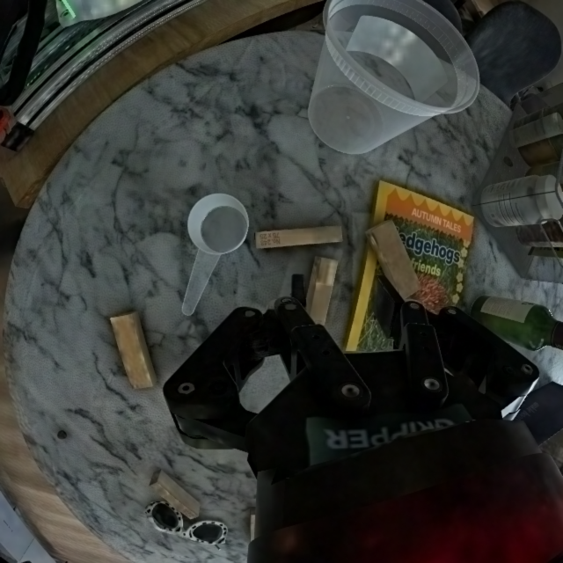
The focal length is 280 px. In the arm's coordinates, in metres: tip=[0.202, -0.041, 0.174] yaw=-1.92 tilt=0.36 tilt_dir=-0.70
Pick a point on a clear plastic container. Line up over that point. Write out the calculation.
Clear plastic container: at (400, 47)
Where the gripper would land: (306, 275)
Offset right in the picture ≈ 0.067 m
Offset up in the picture ≈ 0.207 m
Picture right, in the arm's axes = (cos(yaw), sin(yaw)) = (cos(-1.92), sin(-1.92)) = (-0.342, -0.940)
Picture up, in the arm's axes = (-sin(yaw), cos(yaw)) = (0.940, -0.342)
Move = offset right × picture right + offset up × picture up = 0.067 × (-0.342, -0.940) + 0.207 × (0.940, -0.342) = (0.172, -0.134) m
New position = tip + move = (0.202, -0.041) + (0.172, -0.134) = (0.374, -0.175) m
Distance to move = √(0.172² + (-0.134)²) = 0.218 m
Lined up already (within 0.02 m)? 0.218 ≥ 0.02, so no
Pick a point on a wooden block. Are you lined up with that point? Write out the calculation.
Wooden block: at (276, 241)
Where the gripper would land: (306, 275)
Offset right in the picture ≈ -0.032 m
Offset up in the picture ≈ 0.031 m
Picture right, in the arm's axes = (cos(yaw), sin(yaw)) = (cos(-1.92), sin(-1.92)) = (-0.342, -0.940)
Picture up, in the arm's axes = (-sin(yaw), cos(yaw)) = (0.940, -0.342)
Move = offset right × picture right + offset up × picture up = -0.032 × (-0.342, -0.940) + 0.031 × (0.940, -0.342) = (0.040, 0.019) m
New position = tip + move = (0.202, -0.041) + (0.040, 0.019) = (0.242, -0.022) m
Distance to move = √(0.040² + 0.019²) = 0.044 m
Lined up (within 0.02 m)? 0.044 ≥ 0.02, so no
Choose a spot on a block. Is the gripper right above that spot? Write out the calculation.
Block: at (130, 341)
Where the gripper would land: (306, 275)
Offset right in the picture ≈ -0.169 m
Offset up in the picture ≈ -0.062 m
Picture right, in the arm's axes = (cos(yaw), sin(yaw)) = (cos(-1.92), sin(-1.92)) = (-0.342, -0.940)
Picture up, in the arm's axes = (-sin(yaw), cos(yaw)) = (0.940, -0.342)
Move = offset right × picture right + offset up × picture up = -0.169 × (-0.342, -0.940) + (-0.062) × (0.940, -0.342) = (0.000, 0.180) m
New position = tip + move = (0.202, -0.041) + (0.000, 0.180) = (0.202, 0.139) m
Distance to move = √(0.000² + 0.180²) = 0.180 m
Lined up (within 0.02 m)? 0.180 ≥ 0.02, so no
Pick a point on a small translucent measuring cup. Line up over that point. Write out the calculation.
Small translucent measuring cup: at (207, 223)
Where the gripper would land: (306, 275)
Offset right in the picture ≈ -0.094 m
Offset up in the picture ≈ 0.048 m
Picture right, in the arm's axes = (cos(yaw), sin(yaw)) = (cos(-1.92), sin(-1.92)) = (-0.342, -0.940)
Picture up, in the arm's axes = (-sin(yaw), cos(yaw)) = (0.940, -0.342)
Move = offset right × picture right + offset up × picture up = -0.094 × (-0.342, -0.940) + 0.048 × (0.940, -0.342) = (0.077, 0.072) m
New position = tip + move = (0.202, -0.041) + (0.077, 0.072) = (0.279, 0.031) m
Distance to move = √(0.077² + 0.072²) = 0.105 m
Lined up already (within 0.02 m)? 0.105 ≥ 0.02, so no
